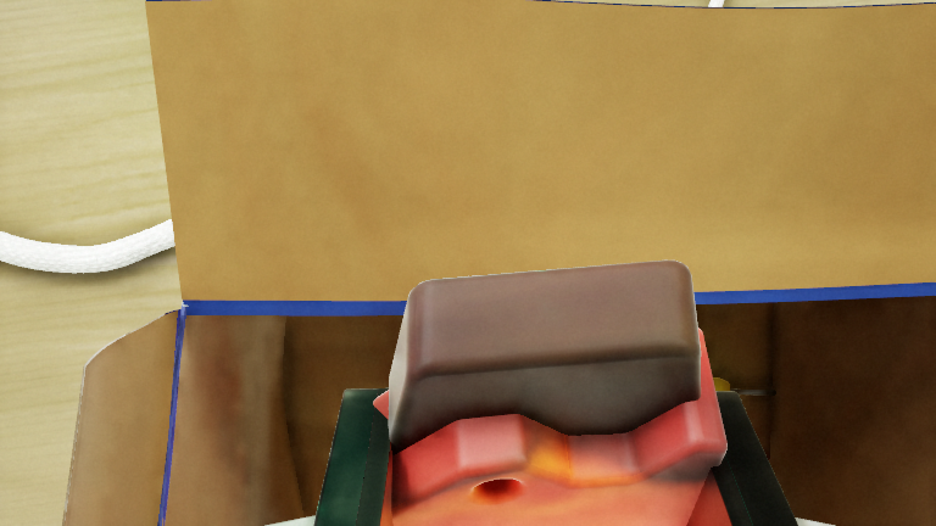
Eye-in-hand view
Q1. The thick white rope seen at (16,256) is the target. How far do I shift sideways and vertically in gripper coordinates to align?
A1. left: 0.220 meters, down: 0.123 meters

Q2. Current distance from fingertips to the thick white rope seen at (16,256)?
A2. 0.428 meters

